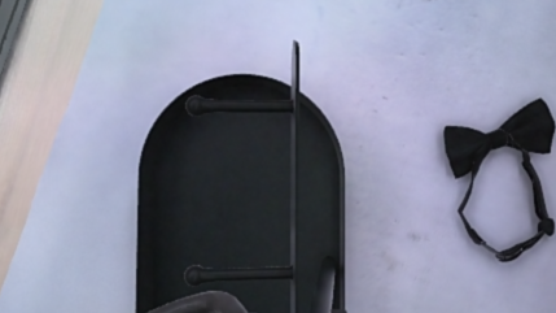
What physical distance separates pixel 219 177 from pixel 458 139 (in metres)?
0.208

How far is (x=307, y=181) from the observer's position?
349mm

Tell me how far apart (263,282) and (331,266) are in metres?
0.068

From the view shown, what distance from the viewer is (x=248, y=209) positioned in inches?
13.84

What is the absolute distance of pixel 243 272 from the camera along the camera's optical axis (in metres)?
0.164

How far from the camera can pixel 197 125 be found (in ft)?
1.186

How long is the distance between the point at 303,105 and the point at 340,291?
0.155m

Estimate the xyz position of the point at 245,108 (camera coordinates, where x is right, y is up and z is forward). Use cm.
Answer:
(-1.2, 1.9, 16.9)

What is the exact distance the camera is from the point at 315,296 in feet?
0.756

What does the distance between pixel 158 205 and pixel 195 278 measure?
0.681 ft

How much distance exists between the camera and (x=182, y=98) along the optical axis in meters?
0.340

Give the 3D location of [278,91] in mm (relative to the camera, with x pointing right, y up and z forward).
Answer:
(1, 54, 358)

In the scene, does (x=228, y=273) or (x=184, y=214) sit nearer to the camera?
(x=228, y=273)

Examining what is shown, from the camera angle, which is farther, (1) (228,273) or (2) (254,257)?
(2) (254,257)

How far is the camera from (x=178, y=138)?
0.362 metres

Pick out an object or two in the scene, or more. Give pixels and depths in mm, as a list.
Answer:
- black bow tie (525, 130): 355 mm

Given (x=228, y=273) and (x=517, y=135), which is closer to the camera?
(x=228, y=273)

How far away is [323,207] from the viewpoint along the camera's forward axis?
0.346 m
